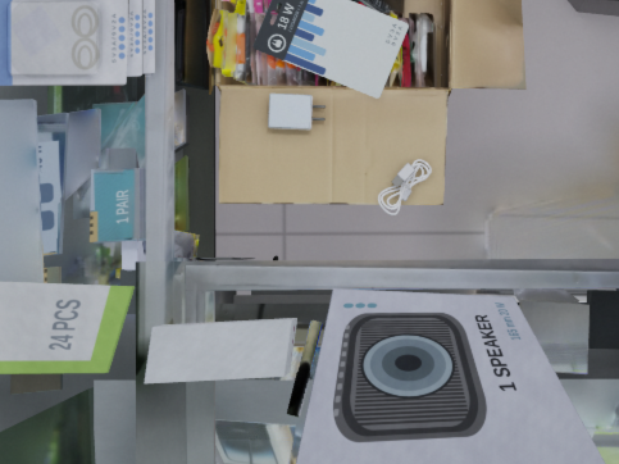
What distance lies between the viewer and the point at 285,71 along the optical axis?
321.5 centimetres

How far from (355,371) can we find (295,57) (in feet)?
1.481

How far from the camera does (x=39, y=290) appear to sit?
3044 mm

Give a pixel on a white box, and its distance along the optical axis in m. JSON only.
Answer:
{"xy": [205, 342], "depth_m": 2.917}

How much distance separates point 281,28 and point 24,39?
363 millimetres

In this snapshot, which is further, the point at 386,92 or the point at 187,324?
the point at 386,92

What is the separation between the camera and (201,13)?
10.912ft

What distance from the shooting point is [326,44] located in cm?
319.4

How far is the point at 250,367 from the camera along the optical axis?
9.561 ft

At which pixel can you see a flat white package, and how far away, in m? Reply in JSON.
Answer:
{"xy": [45, 37], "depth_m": 3.038}

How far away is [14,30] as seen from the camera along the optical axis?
3.040 meters

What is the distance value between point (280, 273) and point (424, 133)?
0.992 ft

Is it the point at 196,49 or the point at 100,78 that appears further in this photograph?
the point at 196,49

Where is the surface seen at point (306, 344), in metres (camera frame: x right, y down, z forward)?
(-0.003, 0.143, 3.028)

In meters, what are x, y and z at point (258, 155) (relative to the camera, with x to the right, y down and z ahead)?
(-0.069, -0.103, 3.197)

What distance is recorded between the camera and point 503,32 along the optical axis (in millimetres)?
3256

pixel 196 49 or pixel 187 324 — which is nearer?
pixel 187 324

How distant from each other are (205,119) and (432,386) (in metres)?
0.657

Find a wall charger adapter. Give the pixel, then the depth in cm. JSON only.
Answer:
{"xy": [292, 114], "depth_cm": 317.2}

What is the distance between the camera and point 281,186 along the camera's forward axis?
3196mm
